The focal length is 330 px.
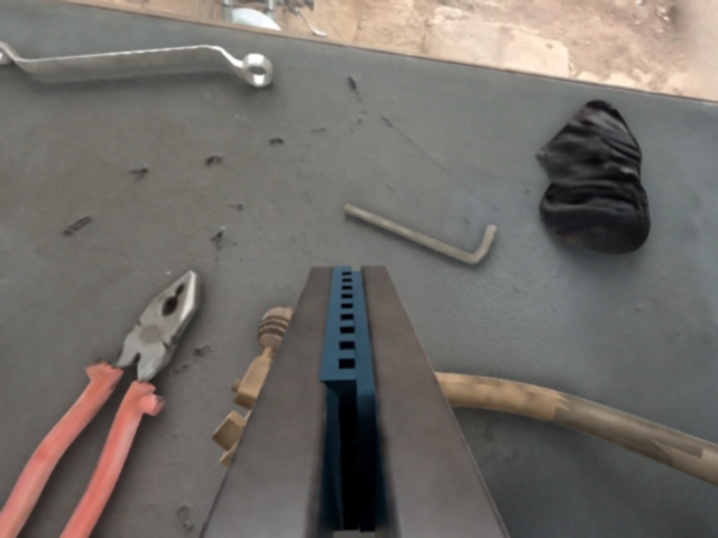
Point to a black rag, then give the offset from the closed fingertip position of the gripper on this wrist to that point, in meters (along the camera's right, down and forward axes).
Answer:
[601,160], offset (0.183, -0.091, 0.165)

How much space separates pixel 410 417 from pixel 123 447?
0.848 ft

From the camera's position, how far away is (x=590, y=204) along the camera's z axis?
0.770 ft

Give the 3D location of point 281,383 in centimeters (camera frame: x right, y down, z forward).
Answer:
(-0.8, 1.3, 3.6)

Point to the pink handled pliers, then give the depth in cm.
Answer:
(155, 330), 22.9 cm

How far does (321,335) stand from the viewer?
0.148 feet

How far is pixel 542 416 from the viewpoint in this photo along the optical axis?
0.211 meters

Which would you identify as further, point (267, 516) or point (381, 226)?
point (381, 226)

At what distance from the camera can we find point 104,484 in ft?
0.667

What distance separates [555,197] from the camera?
0.255 meters

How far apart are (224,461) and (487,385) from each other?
0.524 ft

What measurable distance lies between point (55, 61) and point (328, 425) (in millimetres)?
408

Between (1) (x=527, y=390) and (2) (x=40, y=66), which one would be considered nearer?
(1) (x=527, y=390)

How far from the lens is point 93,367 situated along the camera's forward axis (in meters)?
0.220

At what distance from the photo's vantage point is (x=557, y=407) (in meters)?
0.208

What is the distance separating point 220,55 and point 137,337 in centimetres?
24.4

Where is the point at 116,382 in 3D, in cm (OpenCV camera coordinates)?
(-16.6, 7.8, 22.3)

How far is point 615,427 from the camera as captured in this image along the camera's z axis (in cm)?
19.3

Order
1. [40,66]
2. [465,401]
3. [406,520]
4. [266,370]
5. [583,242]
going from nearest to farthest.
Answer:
[406,520], [266,370], [465,401], [583,242], [40,66]

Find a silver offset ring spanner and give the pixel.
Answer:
(178, 53)
